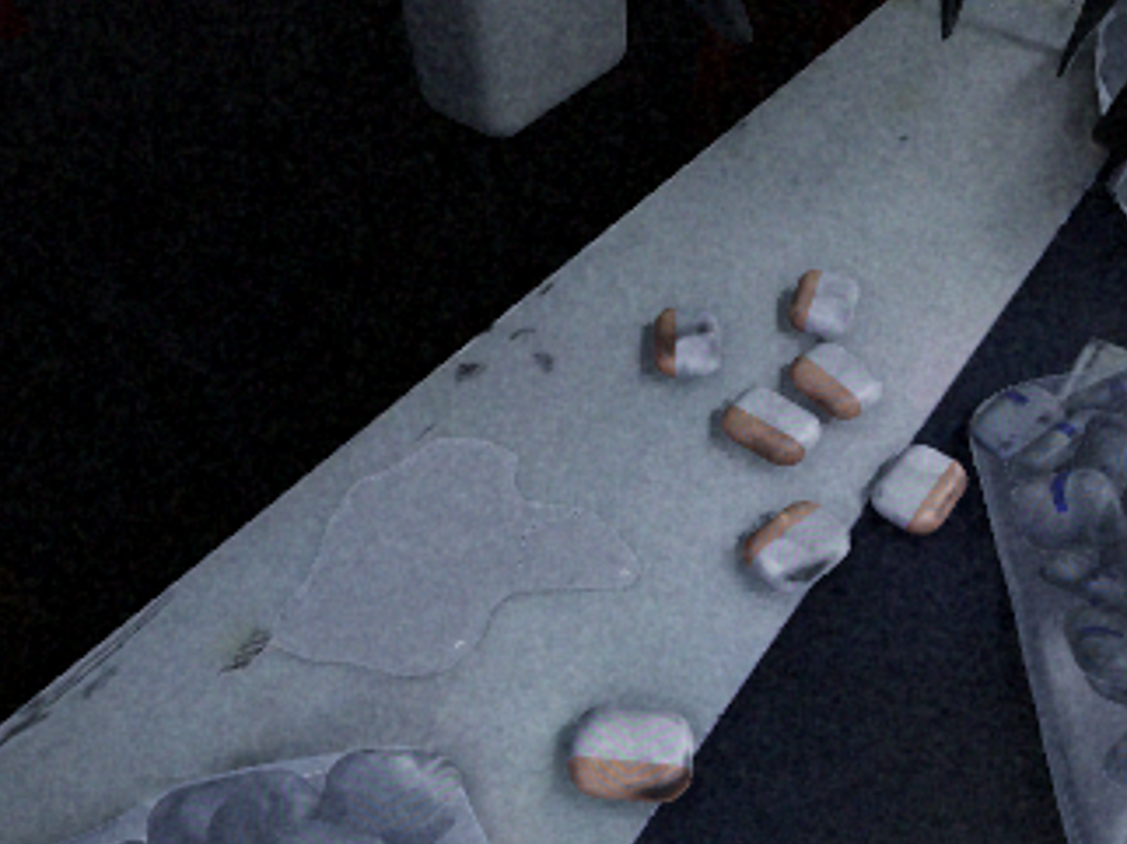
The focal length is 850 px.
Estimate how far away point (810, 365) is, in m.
0.574
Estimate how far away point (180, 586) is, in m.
0.487
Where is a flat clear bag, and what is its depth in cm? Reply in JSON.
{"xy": [369, 586], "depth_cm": 48.5}
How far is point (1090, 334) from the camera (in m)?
0.634
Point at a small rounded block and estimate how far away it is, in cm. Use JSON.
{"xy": [624, 740], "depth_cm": 42.0}
